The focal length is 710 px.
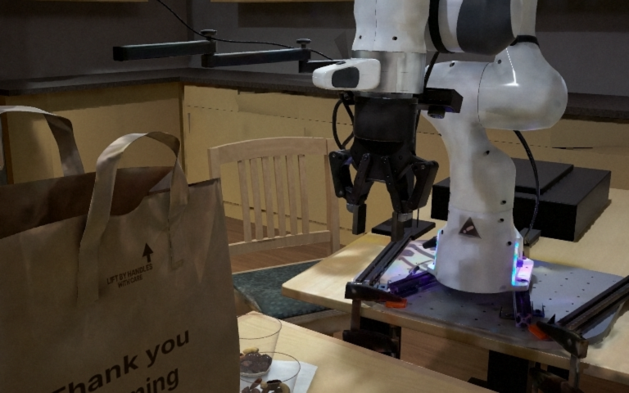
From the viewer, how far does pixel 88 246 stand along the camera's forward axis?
601 mm

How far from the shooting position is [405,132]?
83.2cm

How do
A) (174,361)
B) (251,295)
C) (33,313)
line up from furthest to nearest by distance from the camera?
(251,295), (174,361), (33,313)

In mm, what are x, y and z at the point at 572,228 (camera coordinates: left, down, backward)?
(-595, 75, -1641)

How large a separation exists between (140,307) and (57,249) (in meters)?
0.113

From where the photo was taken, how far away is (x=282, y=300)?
2.176 metres

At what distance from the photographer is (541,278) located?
1.381 metres

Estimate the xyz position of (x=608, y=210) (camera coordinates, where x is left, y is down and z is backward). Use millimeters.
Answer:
(-791, 39, -1915)

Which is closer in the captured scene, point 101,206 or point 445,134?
point 101,206

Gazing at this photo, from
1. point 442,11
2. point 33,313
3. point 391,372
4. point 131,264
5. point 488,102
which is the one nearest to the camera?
point 33,313

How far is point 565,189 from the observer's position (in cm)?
176.6

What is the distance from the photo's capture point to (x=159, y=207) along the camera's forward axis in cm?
67.6

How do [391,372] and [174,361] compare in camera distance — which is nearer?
[174,361]

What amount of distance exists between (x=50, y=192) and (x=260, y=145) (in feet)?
5.744

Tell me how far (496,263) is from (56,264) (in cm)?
83.3

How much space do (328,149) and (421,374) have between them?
60.84 inches

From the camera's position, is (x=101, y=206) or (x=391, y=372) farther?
(x=391, y=372)

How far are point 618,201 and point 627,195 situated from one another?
96 mm

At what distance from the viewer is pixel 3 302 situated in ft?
1.759

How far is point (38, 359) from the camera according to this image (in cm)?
57.3

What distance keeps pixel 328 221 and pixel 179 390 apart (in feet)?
6.183

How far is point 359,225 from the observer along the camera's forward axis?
89.1 centimetres

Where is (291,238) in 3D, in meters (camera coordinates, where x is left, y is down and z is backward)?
(0.083, 0.150, -2.536)
